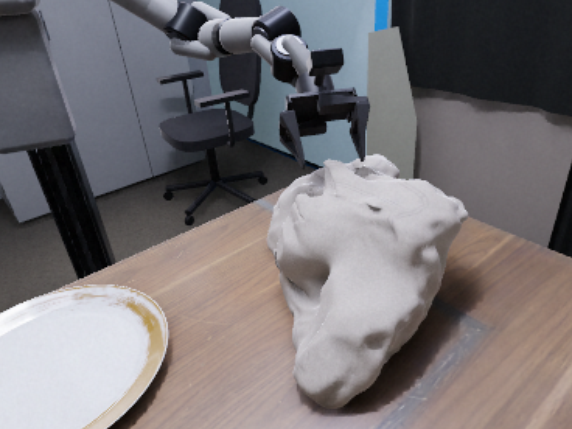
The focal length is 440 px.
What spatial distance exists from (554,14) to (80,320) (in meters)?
1.662

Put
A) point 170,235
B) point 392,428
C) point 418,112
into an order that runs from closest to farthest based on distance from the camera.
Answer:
point 392,428, point 418,112, point 170,235

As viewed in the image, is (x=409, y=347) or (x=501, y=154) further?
(x=501, y=154)

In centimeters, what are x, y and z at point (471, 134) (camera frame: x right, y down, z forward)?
(80.8, -34.8, 186.1)

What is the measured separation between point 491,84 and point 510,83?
0.227ft

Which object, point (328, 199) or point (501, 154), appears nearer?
point (328, 199)

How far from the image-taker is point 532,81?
5.151 ft

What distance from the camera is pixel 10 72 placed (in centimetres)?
93.1

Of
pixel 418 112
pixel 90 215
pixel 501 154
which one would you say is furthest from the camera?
pixel 418 112

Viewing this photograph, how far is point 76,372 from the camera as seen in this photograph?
0.513 m

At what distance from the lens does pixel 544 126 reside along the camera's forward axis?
1.616 m

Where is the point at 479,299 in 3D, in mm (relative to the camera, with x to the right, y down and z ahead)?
(254, 111, 563)

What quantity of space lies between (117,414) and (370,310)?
27.3 centimetres

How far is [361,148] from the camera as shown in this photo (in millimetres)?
604

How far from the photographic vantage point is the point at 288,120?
597 mm

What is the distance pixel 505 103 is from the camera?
1696 mm

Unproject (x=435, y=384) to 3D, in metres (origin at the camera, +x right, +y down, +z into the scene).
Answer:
(0.160, 0.181, 0.459)

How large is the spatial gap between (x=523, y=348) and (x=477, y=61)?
1.477m

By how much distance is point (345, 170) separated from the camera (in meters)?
0.585

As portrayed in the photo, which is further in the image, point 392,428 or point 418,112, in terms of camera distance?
point 418,112

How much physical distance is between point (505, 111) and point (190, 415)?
170.6 cm

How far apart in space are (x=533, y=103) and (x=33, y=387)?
174.3cm

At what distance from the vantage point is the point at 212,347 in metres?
0.531
